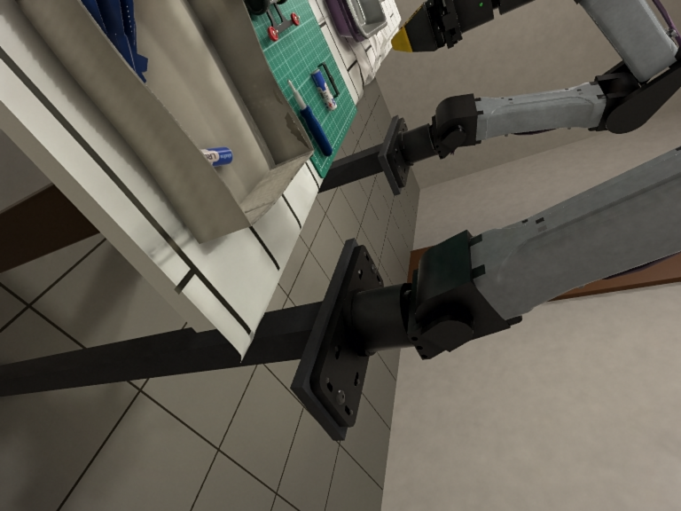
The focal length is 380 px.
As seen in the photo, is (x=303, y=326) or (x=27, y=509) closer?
(x=303, y=326)

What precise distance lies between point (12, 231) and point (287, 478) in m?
1.40

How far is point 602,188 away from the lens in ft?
0.88

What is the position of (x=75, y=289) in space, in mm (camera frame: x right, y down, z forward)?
(-627, 81, 909)

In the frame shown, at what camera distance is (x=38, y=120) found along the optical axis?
0.18 metres

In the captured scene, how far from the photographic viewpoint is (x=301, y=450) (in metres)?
1.51

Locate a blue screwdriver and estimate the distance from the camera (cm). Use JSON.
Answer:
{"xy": [307, 110], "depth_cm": 41.0}

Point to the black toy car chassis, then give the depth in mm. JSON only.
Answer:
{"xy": [271, 30], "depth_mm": 377}

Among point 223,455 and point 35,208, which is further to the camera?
point 223,455

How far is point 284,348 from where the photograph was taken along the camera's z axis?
42.5 cm

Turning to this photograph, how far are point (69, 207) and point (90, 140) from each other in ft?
0.24

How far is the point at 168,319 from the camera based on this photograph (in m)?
1.11

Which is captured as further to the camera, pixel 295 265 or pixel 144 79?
pixel 295 265

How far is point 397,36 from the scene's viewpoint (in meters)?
0.56

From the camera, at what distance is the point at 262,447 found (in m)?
1.33

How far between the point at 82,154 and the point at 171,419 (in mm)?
1044

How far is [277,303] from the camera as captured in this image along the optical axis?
158.3cm

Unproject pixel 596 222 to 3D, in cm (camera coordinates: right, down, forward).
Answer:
(16.8, -2.2, 25.3)

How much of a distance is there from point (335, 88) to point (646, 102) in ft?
1.58
